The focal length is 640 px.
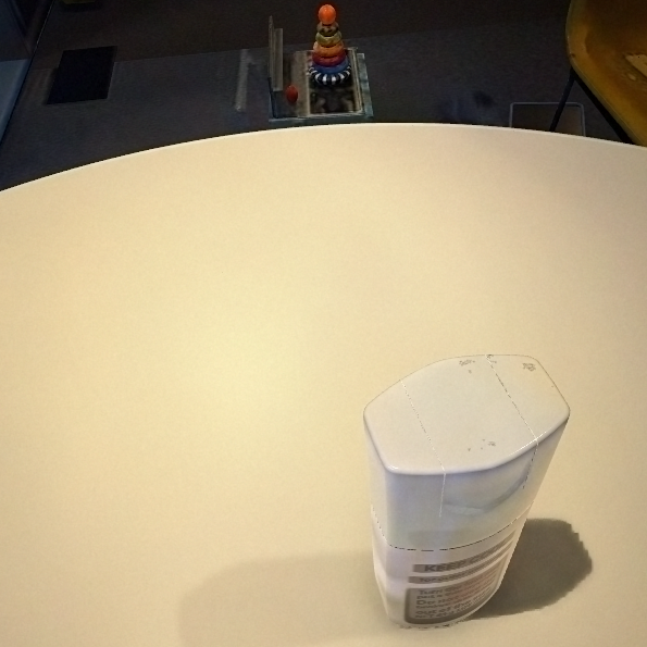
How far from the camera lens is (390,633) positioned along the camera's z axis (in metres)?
0.227

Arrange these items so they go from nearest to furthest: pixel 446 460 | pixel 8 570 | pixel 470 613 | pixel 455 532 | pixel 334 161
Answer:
pixel 446 460, pixel 455 532, pixel 470 613, pixel 8 570, pixel 334 161

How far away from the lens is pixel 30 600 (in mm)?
245

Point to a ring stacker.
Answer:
(333, 41)

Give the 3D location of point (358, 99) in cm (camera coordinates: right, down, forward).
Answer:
(9.6, -61.7, 176.6)

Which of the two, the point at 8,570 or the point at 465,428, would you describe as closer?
the point at 465,428

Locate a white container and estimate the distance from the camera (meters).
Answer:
(400,579), 0.191 meters

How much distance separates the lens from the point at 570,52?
1.111 meters

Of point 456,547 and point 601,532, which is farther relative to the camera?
point 601,532

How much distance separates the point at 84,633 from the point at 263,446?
0.098 meters

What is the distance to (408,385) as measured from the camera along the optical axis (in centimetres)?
15.3

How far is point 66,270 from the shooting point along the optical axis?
0.368 meters

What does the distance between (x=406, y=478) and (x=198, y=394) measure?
0.180 metres

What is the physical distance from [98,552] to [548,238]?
27.4 centimetres

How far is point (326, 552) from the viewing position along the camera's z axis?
0.248m

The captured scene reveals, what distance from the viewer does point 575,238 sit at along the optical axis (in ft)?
1.153

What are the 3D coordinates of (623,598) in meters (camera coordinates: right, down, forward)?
(0.108, 0.099, 0.228)

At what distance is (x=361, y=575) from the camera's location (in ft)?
0.790

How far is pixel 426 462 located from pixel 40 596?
7.30 inches
